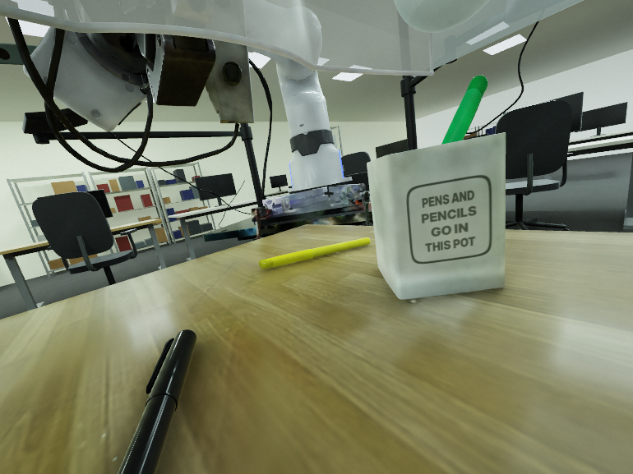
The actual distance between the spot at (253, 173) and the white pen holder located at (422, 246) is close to 83.9 cm.
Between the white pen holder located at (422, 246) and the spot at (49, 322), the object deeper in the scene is the spot at (49, 322).
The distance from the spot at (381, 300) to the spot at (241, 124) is 88.4 cm.
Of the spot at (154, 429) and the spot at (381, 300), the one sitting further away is the spot at (381, 300).
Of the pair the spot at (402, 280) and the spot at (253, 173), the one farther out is the spot at (253, 173).
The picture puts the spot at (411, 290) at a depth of 17.0 cm.
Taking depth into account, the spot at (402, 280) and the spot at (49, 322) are 33.1 cm apart.
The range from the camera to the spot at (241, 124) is 87.2 cm.
